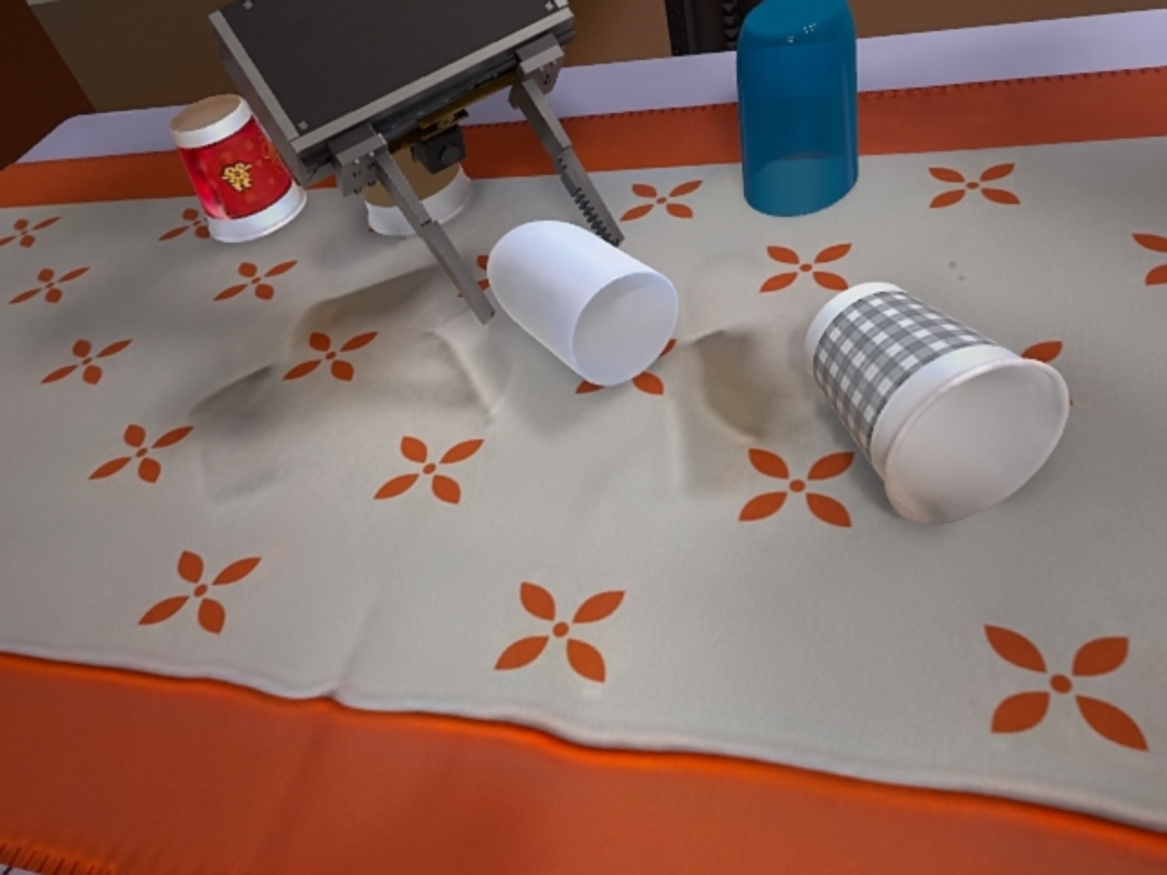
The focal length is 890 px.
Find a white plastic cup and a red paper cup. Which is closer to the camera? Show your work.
White plastic cup: pixel (608, 314), depth ≈ 47.9 cm
Red paper cup: pixel (258, 201), depth ≈ 61.6 cm
Compare the depths: 47.9 < 61.6
Closer to the camera: white plastic cup
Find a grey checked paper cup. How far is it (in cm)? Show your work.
Pixel: (938, 467)
Edge pixels: (804, 351), (1035, 472)
Apparent size = √((1035 − 804)² + (472 − 351)²) = 261 px
Actual size ≈ 10.3 cm
Distance from the camera = focal length × actual size ÷ apparent size = 890 × 10.3 ÷ 261 = 35.1 cm
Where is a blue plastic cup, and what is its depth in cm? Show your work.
Pixel: (815, 166)
Edge pixels: (738, 109), (856, 107)
Apparent size = √((856 − 738)² + (109 − 107)²) = 118 px
Actual size ≈ 6.5 cm
Distance from the camera = focal length × actual size ÷ apparent size = 890 × 6.5 ÷ 118 = 49.0 cm
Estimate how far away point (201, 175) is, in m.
0.60
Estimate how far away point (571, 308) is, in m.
0.41
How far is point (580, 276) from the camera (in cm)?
41.7
